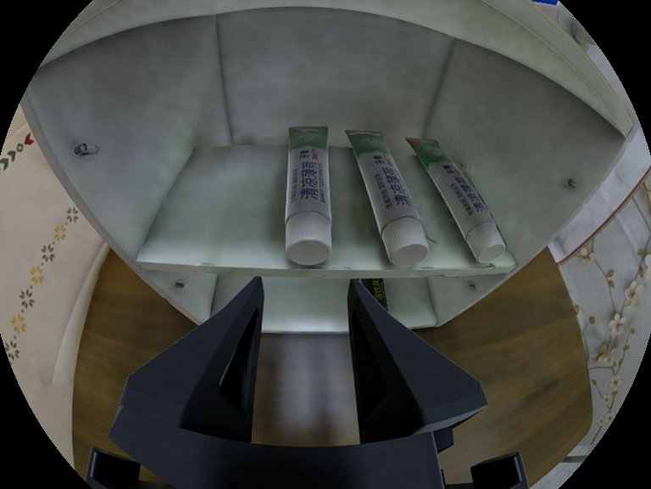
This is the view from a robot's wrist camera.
Measured from the camera, pixel 308,301 is twenty-nine centimetres away.
Measured from the camera, pixel 199,142 is twenty-one centimetres away.
Measured from the camera, pixel 527,353 is twenty-six centimetres away.
